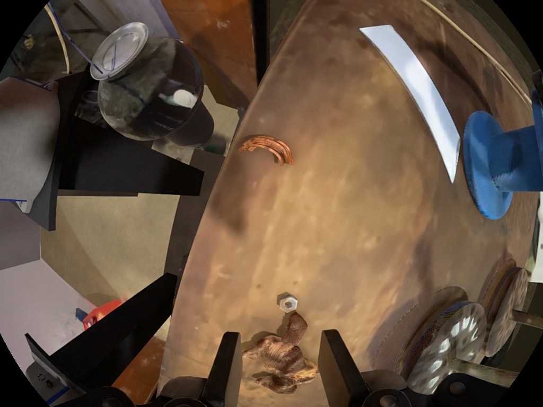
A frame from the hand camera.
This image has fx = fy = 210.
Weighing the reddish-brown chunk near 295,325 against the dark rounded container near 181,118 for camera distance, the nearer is the reddish-brown chunk.
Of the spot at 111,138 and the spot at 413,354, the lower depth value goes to the spot at 413,354.
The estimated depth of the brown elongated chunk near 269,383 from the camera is 14 cm.
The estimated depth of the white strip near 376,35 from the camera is 15 cm.
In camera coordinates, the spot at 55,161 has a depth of 14 cm.
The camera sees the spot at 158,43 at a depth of 43 cm.
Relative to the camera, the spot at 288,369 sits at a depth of 14 cm.
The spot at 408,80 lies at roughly 15 cm from the camera.
